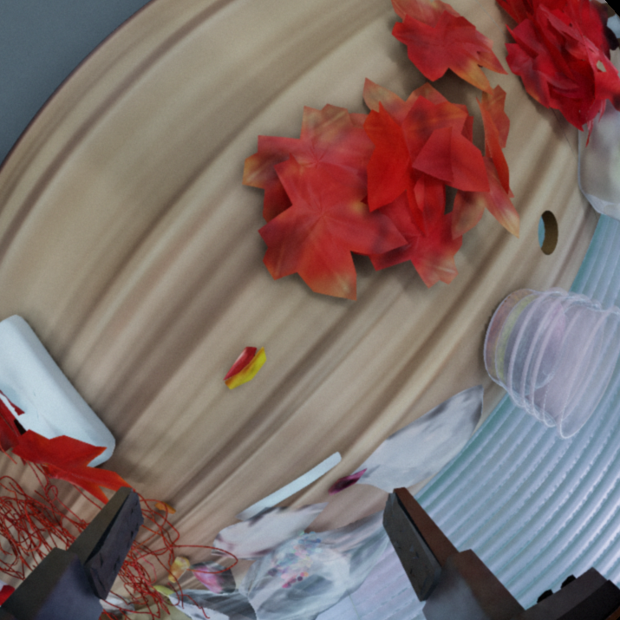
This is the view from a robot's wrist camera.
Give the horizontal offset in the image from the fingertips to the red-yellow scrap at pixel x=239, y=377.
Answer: Left: 2.0 cm
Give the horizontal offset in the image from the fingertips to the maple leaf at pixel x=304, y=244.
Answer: Right: 2.9 cm
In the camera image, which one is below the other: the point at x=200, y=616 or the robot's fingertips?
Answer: The point at x=200, y=616
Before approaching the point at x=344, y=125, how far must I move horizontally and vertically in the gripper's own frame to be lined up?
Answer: Right: 6.1 cm; up: 20.1 cm
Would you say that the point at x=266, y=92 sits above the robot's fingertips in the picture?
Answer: Yes
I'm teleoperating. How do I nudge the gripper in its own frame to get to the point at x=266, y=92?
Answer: Right: 0.2 cm; up: 23.2 cm; forward: 13.6 cm
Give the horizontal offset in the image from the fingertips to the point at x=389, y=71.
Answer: Right: 11.4 cm
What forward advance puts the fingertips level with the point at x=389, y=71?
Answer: 14.7 cm
